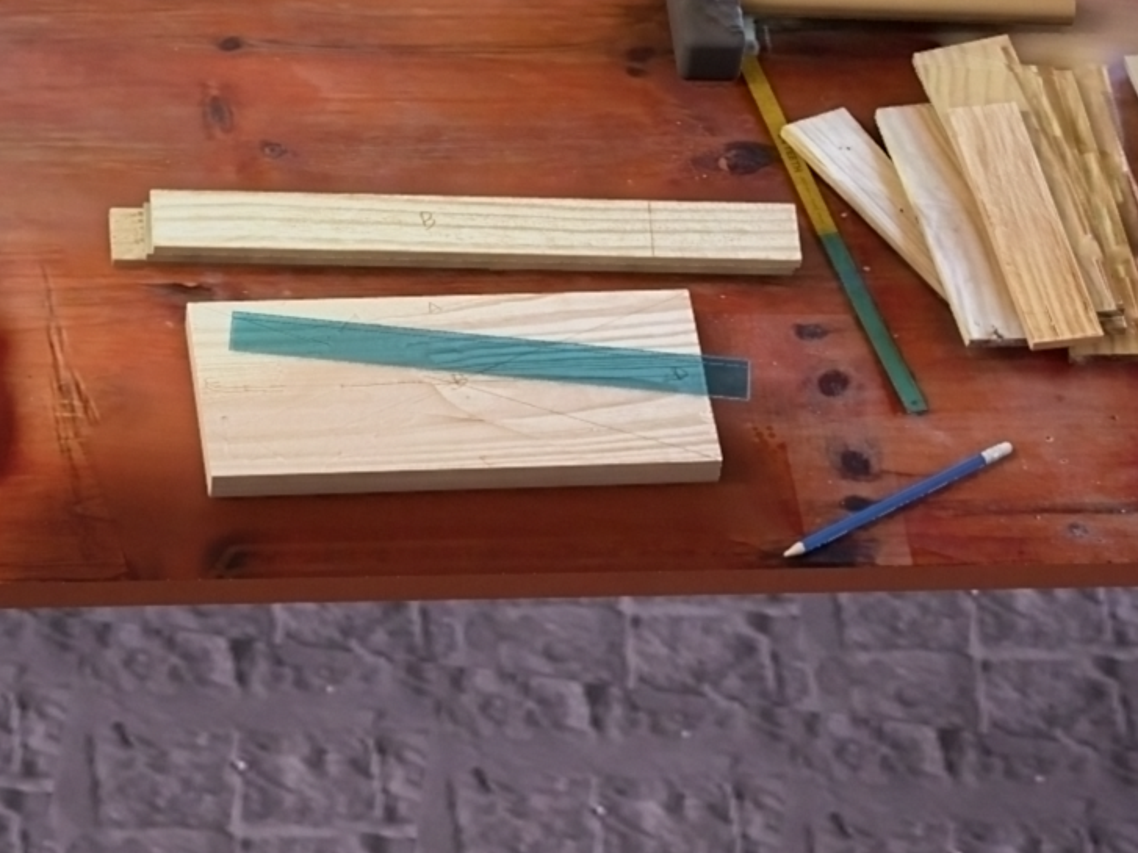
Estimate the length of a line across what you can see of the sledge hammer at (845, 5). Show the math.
Real span ≈ 26.7 cm
Opposite edges: (667, 5), (1074, 5)
Apparent span = 1074 − 667 = 407 px
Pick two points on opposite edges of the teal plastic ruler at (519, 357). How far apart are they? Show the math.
Real span ≈ 31.3 cm
Opposite edges: (230, 330), (749, 380)
Apparent span = √((749 − 230)² + (380 − 330)²) = 521 px
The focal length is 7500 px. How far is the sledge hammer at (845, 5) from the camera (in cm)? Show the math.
Distance from the camera = focal length × real span ÷ apparent span = 7500 × 26.7 ÷ 407 = 492.0 cm
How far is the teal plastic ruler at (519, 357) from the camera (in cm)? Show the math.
Distance from the camera = focal length × real span ÷ apparent span = 7500 × 31.3 ÷ 521 = 450.6 cm
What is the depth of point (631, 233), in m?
4.582
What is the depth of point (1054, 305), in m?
4.573
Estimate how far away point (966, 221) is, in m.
4.635
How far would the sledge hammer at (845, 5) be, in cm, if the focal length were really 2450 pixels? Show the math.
Distance from the camera = focal length × real span ÷ apparent span = 2450 × 26.7 ÷ 407 = 160.7 cm
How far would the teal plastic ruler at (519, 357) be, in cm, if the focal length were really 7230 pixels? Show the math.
Distance from the camera = focal length × real span ÷ apparent span = 7230 × 31.3 ÷ 521 = 434.4 cm
